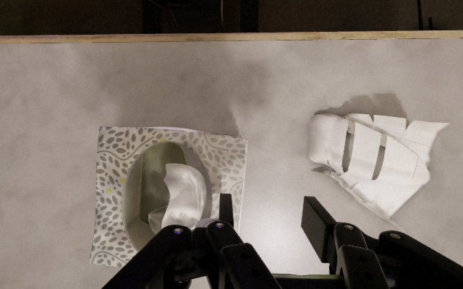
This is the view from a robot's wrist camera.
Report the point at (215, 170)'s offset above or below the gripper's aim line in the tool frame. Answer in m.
Up by 0.016 metres

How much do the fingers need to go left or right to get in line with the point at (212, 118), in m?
Left by 0.043 metres

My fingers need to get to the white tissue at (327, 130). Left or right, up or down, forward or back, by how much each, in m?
Right by 0.092 metres, up by 0.030 metres and forward by 0.137 metres

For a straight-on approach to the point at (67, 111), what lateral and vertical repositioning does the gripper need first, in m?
Left by 0.225 metres and up by 0.049 metres

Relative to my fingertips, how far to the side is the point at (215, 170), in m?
Left by 0.034 metres

